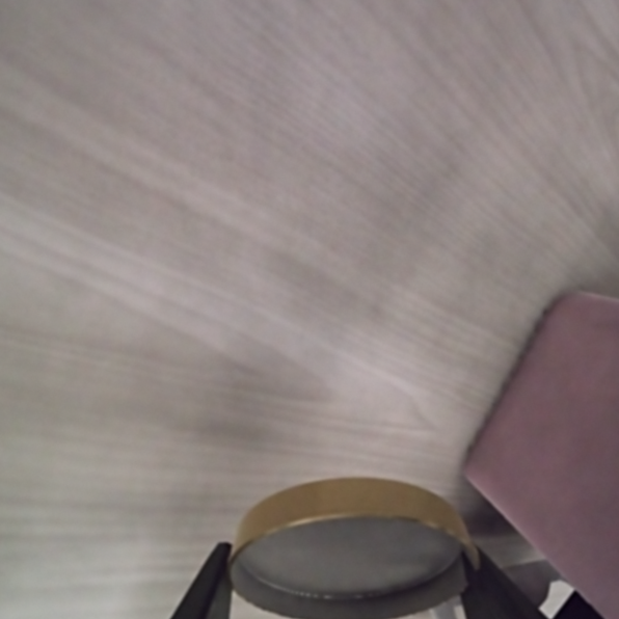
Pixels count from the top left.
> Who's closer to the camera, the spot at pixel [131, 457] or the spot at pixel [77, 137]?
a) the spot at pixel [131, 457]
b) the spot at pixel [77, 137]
b
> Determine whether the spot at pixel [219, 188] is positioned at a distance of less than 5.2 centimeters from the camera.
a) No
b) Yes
a
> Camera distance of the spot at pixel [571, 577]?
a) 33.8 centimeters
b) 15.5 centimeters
b
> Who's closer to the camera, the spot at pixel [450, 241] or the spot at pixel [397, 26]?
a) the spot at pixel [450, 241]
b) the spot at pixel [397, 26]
b
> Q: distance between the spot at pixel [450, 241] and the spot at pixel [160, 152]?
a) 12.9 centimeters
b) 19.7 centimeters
a
